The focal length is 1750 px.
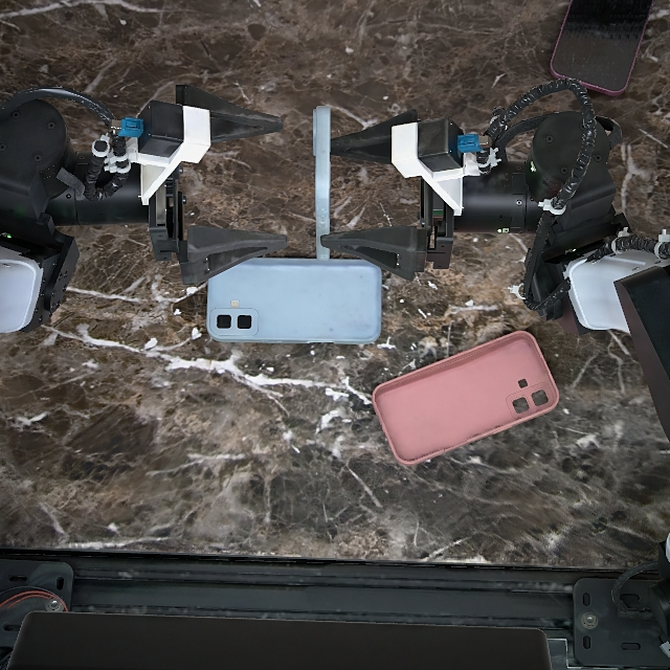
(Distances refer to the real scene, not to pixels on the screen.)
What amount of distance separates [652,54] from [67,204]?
1.898ft

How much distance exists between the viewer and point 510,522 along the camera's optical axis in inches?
57.57

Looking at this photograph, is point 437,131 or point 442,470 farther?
point 442,470

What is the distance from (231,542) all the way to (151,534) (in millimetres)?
68

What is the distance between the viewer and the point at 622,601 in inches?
56.09

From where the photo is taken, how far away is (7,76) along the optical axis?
1578 mm

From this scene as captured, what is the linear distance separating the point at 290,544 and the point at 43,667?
0.942 meters

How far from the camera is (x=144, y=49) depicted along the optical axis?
1585mm

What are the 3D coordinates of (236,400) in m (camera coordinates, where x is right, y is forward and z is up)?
(-0.084, 1.492, -0.056)

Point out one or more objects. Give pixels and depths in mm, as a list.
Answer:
- pink phone case [441, 410]: 1486 mm
- light blue phone case [318, 149]: 1283 mm

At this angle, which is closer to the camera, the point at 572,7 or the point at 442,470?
the point at 442,470

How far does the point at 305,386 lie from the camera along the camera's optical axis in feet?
4.907

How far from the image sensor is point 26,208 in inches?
49.70

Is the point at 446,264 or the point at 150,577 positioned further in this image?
the point at 150,577

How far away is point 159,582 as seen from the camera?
4.754 ft

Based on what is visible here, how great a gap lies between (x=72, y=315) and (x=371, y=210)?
0.276 meters

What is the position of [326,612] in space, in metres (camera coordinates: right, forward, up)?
(-0.007, 1.450, -0.230)

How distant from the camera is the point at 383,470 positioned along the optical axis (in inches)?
58.07
